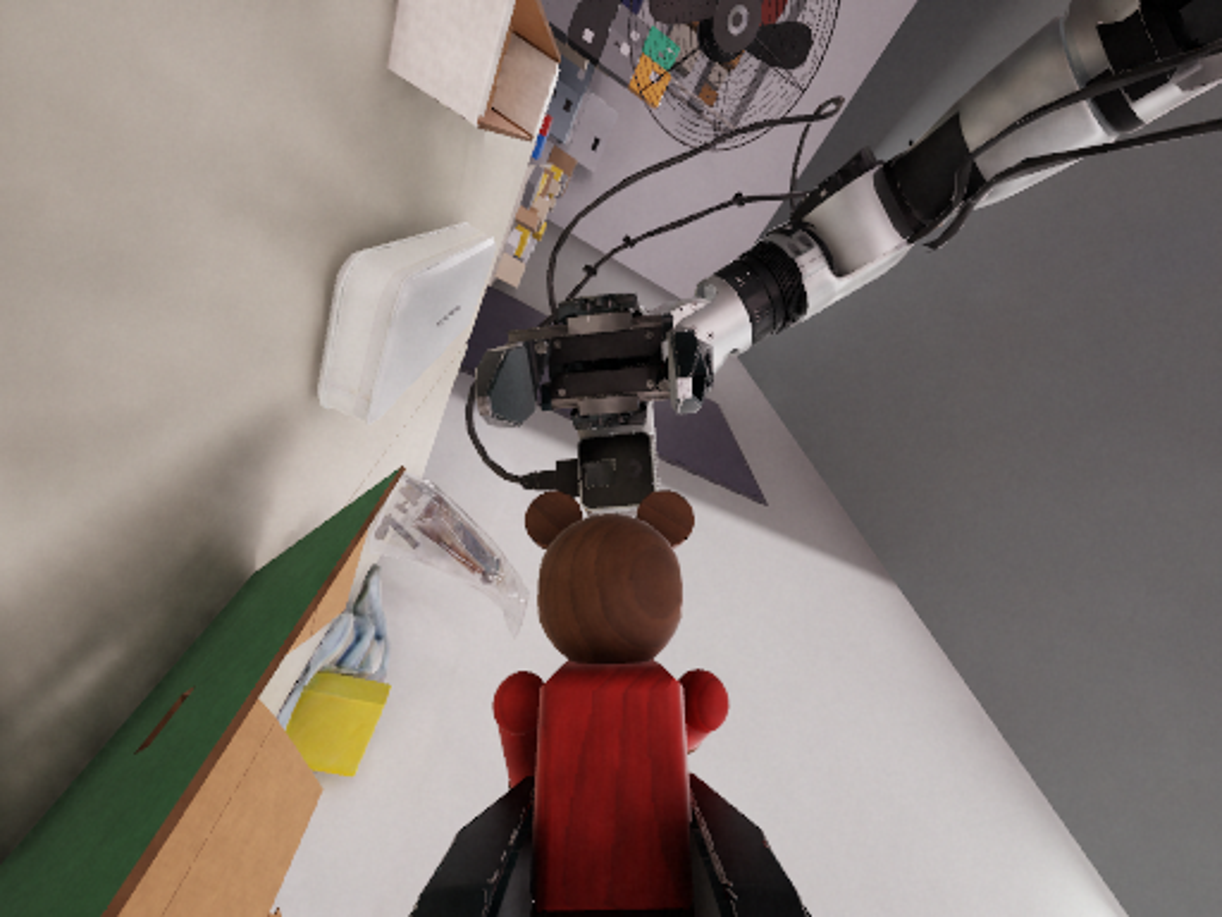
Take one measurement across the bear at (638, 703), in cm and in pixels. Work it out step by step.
Actual size: about 3.9 cm
Edges: (491, 703), (729, 703)
Size in the image = 729 - 491 = 238 px
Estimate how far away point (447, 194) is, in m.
0.289
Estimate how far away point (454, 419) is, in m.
1.197
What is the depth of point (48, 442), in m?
0.092
